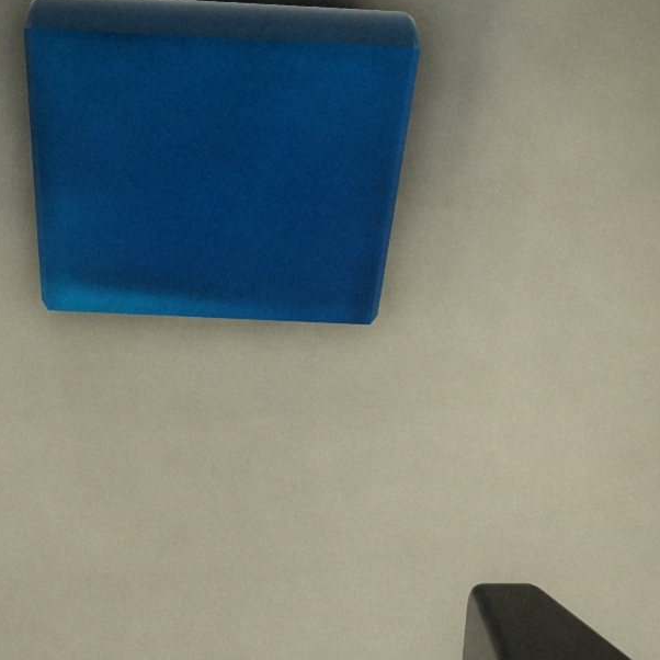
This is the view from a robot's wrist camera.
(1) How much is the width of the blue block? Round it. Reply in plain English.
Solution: About 3 centimetres across.
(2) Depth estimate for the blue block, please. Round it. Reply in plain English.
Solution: Roughly 12 centimetres.
